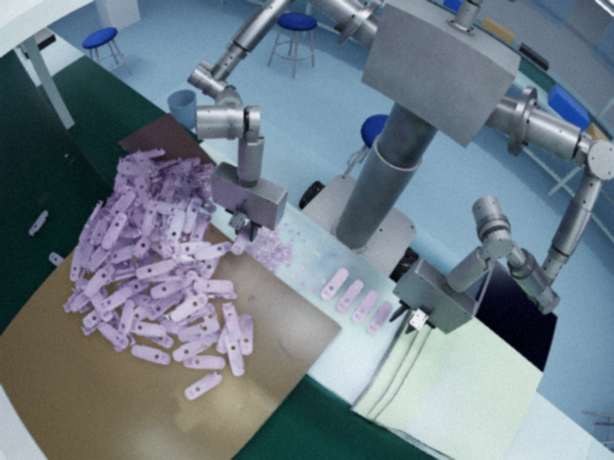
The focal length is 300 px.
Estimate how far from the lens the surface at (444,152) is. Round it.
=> 2.10 m
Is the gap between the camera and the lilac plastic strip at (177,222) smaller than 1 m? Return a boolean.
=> true
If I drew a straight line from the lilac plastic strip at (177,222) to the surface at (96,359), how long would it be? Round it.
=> 0.40 m
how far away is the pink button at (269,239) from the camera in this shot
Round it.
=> 0.76 m
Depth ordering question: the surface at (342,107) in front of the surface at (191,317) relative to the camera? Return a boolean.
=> false
